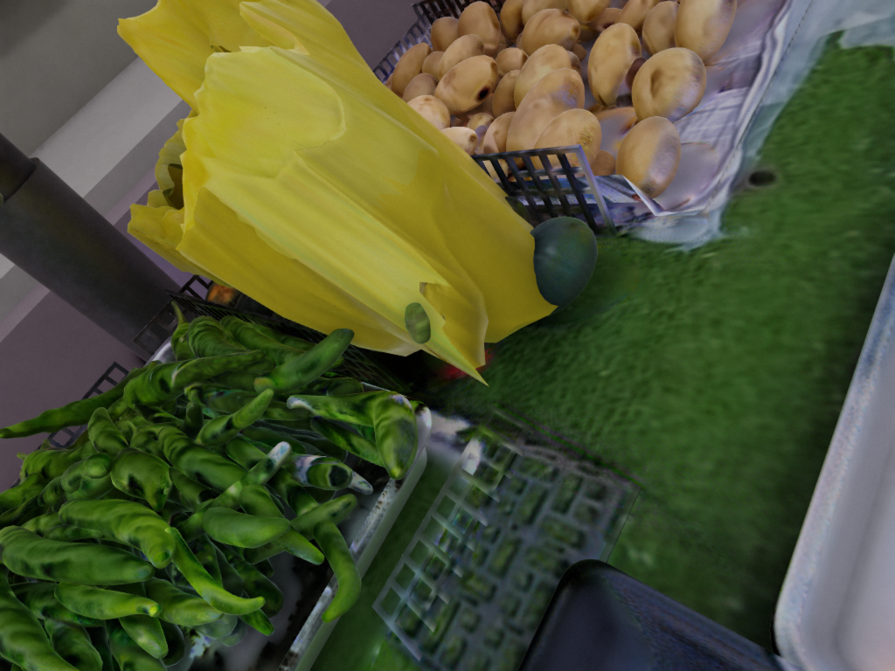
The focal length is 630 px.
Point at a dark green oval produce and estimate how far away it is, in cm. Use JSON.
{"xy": [559, 282], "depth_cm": 55.9}
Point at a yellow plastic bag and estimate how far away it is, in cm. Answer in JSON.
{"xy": [293, 231], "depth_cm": 46.7}
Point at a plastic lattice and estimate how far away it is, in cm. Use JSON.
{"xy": [465, 541], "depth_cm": 50.0}
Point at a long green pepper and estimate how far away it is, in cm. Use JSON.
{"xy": [21, 556], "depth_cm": 53.8}
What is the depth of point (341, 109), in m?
0.478
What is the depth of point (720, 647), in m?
0.349
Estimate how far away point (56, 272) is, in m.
1.056
